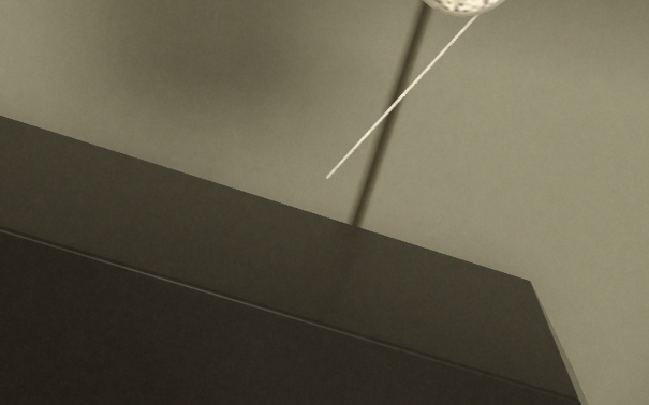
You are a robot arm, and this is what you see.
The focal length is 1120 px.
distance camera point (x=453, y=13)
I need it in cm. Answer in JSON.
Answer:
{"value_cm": 10.4}
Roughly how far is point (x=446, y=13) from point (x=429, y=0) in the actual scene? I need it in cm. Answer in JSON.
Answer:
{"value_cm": 0.2}
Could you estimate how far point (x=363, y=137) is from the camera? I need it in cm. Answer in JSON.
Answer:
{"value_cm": 10.8}
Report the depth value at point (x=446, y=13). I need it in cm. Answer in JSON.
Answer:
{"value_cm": 10.4}
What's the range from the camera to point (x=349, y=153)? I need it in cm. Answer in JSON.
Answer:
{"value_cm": 10.9}
